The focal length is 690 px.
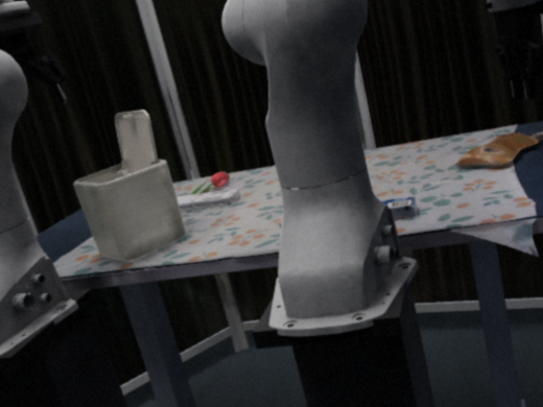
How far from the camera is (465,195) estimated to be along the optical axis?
113.5 centimetres

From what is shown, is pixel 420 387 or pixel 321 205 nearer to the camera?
pixel 321 205

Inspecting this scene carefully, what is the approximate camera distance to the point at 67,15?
198.2 centimetres

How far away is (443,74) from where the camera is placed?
192.1 cm

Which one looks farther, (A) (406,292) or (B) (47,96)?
(B) (47,96)

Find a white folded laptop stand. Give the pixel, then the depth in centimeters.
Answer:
(227,195), 145.9 centimeters

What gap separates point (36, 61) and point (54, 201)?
0.68 m

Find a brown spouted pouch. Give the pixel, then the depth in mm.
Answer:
(496, 153), 1241 mm

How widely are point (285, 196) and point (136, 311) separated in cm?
79.6

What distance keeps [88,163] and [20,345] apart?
1.18 meters

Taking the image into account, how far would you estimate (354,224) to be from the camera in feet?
2.61

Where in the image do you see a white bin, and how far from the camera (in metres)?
(135, 209), 1.222 metres

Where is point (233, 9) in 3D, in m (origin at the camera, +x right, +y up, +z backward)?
(-0.044, 0.227, -0.819)

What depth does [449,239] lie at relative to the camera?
1.02 meters

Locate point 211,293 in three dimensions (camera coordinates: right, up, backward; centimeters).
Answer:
(-20.0, -30.3, -233.1)

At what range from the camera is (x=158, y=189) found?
49.20 inches

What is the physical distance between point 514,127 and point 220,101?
96.2cm

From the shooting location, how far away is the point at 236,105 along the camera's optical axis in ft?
7.05

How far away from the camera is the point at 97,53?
2.04 metres

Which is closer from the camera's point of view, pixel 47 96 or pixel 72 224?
pixel 72 224
